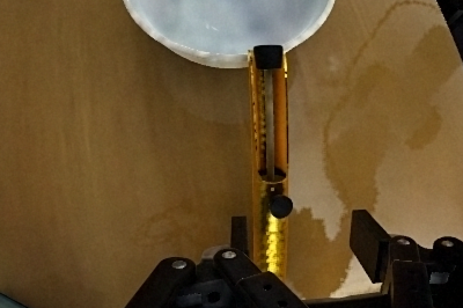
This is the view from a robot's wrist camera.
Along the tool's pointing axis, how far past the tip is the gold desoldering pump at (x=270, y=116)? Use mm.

7 mm or so.

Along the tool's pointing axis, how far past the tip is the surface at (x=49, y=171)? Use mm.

56 mm or so.

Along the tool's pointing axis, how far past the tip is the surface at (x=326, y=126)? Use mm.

70 mm or so.

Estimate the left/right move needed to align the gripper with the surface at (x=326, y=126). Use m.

Looks like 0.031 m to the right.

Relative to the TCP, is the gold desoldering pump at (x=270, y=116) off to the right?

no

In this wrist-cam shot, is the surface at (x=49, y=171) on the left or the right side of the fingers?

Easy: left.

